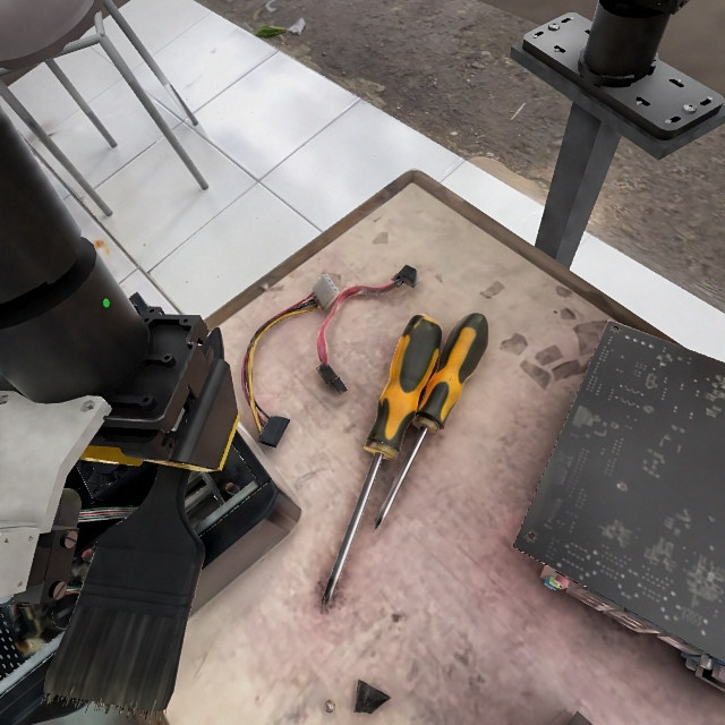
| the black handled cleaning brush @ x=129, y=646 or the red cable @ x=326, y=375 in front | black handled cleaning brush |
| the long yellow handled screwdriver @ x=384, y=443 depth value (inches) | 12.7 |
| d(the red cable @ x=326, y=375, the black handled cleaning brush @ x=129, y=646) (inches) | 7.9 |
